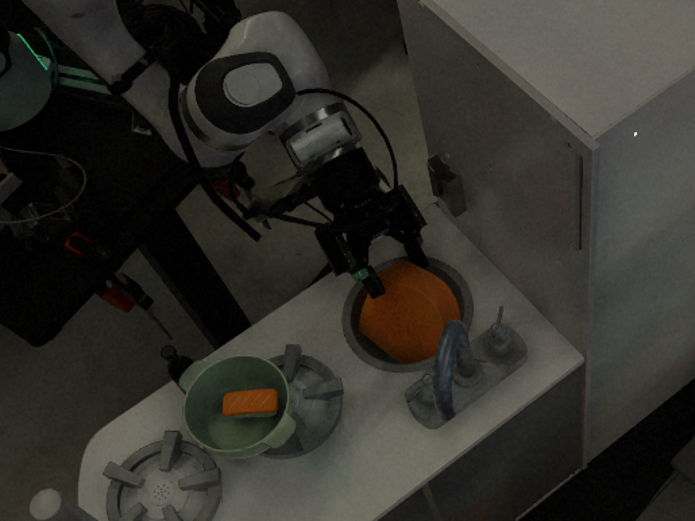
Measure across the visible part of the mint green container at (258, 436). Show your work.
True span ≈ 12.2 cm
Edges: (182, 415), (291, 398)
Span in pixels = sqrt((291 - 182)^2 + (415 - 398)^2) = 110 px
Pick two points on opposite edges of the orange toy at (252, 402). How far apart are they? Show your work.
True span ≈ 6.2 cm
Edges: (222, 404), (277, 402)
Span in pixels = sqrt((277 - 222)^2 + (404 - 402)^2) = 55 px
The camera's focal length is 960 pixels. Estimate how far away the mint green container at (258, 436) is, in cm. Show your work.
Depth = focal length * true span / span in pixels = 960 * 12.2 / 110 = 106.5 cm
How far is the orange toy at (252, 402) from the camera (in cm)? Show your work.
Depth = focal length * true span / span in pixels = 960 * 6.2 / 55 = 108.2 cm
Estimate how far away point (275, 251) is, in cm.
235.9
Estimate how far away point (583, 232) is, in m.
0.917
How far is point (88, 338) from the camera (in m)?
2.309
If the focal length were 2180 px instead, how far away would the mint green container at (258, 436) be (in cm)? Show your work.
Depth = focal length * true span / span in pixels = 2180 * 12.2 / 110 = 241.8 cm
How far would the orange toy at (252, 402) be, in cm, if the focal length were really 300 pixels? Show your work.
Depth = focal length * true span / span in pixels = 300 * 6.2 / 55 = 33.8 cm
